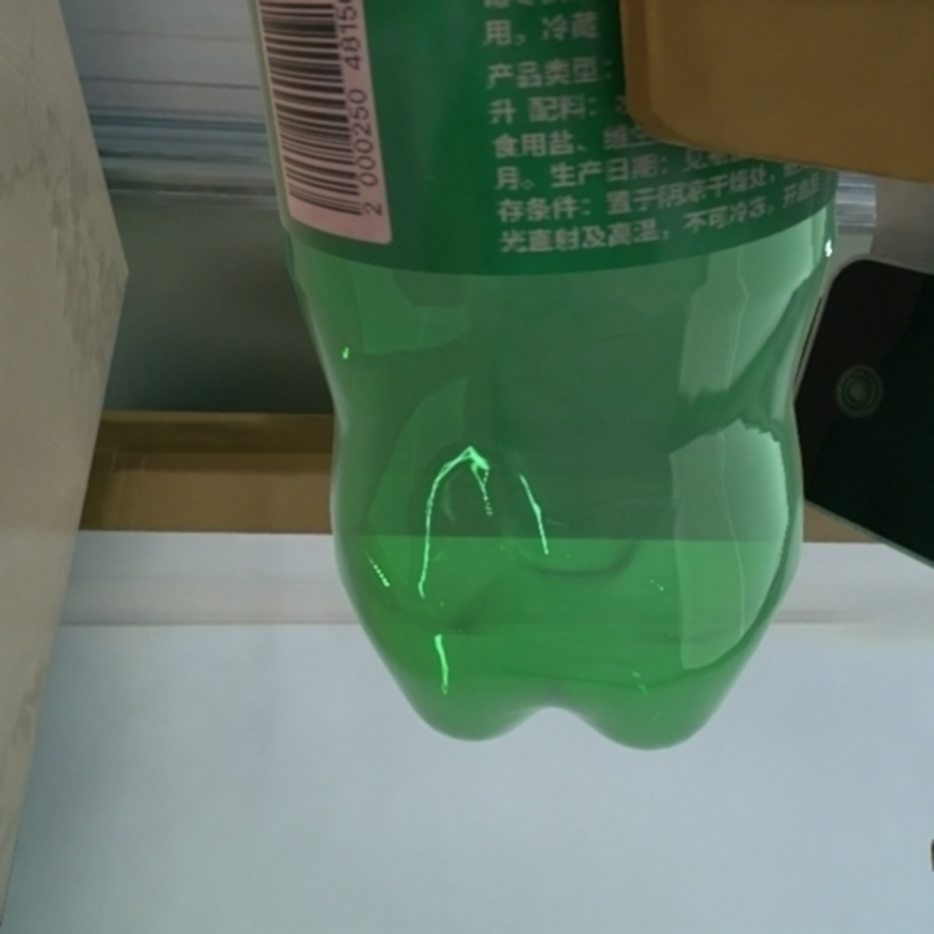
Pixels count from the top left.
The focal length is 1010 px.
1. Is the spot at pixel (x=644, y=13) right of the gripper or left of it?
right
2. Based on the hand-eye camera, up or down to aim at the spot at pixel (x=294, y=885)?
down
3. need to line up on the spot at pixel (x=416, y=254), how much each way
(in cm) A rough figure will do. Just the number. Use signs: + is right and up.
(+0, +5)
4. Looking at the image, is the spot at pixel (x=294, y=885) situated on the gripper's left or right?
left
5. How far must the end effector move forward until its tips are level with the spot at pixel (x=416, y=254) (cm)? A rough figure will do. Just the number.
2
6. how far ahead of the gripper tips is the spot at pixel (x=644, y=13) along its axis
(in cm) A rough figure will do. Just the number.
1
